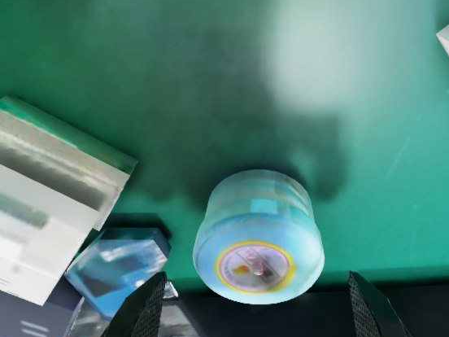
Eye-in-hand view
<question>gripper to the spot at (280, 207): go left or go right?</question>
<answer>Confirmed: right.</answer>
<question>Would the hand remain short of the spot at (280, 207) following a 3 centimetres forward move along its axis?</question>
<answer>No</answer>
<question>Gripper needs to face the spot at (71, 216). What's the shift across and up/down (centimetres)?</question>
<answer>Move 7 centimetres left and 2 centimetres up.</answer>
<question>Based on this wrist cam shot, is the spot at (16, 206) left of where the TCP is now?</question>
<answer>Yes</answer>
<question>How far off is the spot at (71, 216) from whoever took this picture (centimetres)?</question>
<answer>13 centimetres or so.</answer>
<question>What is the projected distance from the fingertips to the spot at (16, 206) along the approach direction (centimetres)?</question>
<answer>1 centimetre.</answer>
